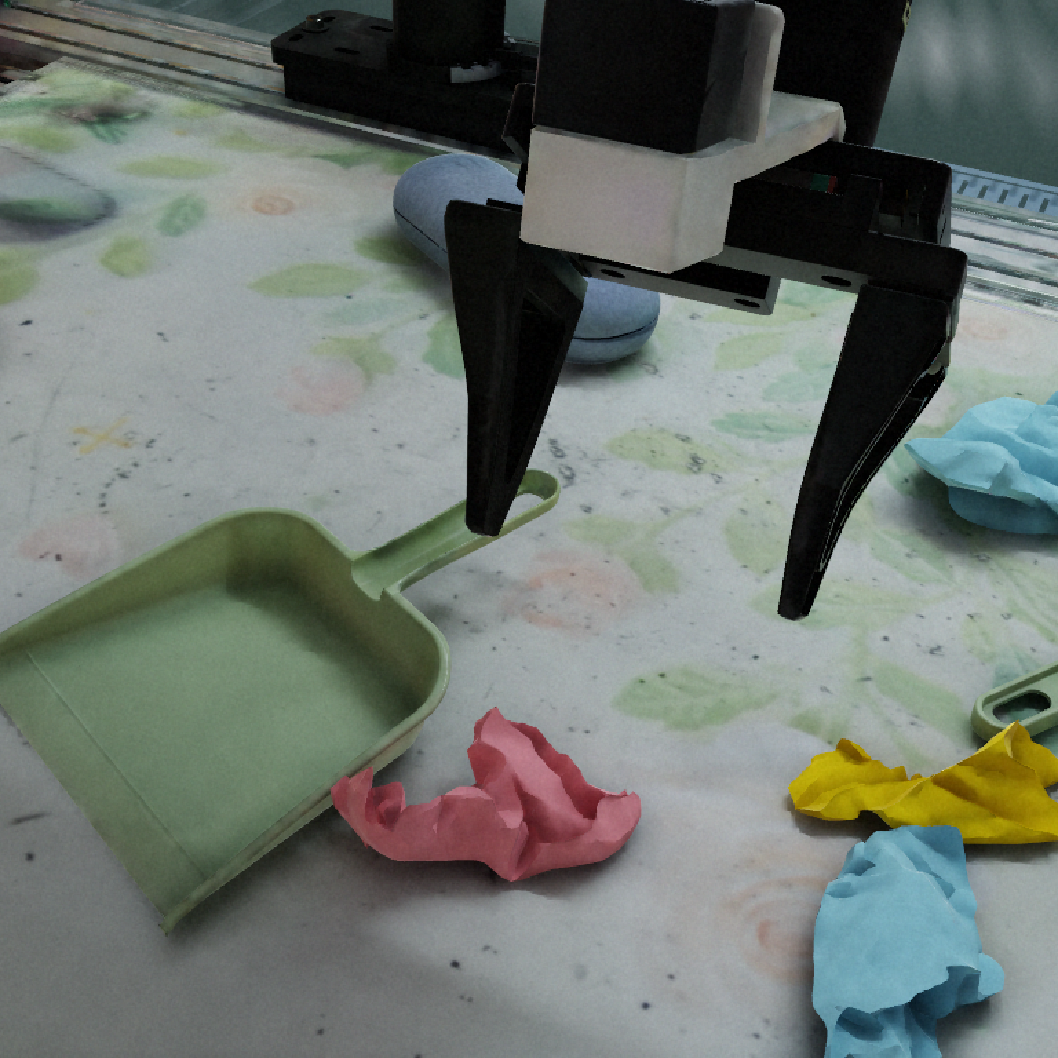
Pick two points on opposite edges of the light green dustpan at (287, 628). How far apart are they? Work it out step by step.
Real size ≈ 15.2 cm
Endpoints: (68, 793), (458, 501)
Size in pixels = sqrt((458 - 68)^2 + (793 - 501)^2) = 487 px
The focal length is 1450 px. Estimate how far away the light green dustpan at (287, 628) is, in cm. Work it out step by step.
Distance = focal length * real size / size in pixels = 1450 * 15.2 / 487 = 45.3 cm
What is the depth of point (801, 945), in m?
0.399
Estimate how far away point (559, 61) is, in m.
0.244
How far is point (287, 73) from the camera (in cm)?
82.2
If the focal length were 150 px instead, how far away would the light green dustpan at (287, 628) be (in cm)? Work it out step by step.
Distance = focal length * real size / size in pixels = 150 * 15.2 / 487 = 4.7 cm
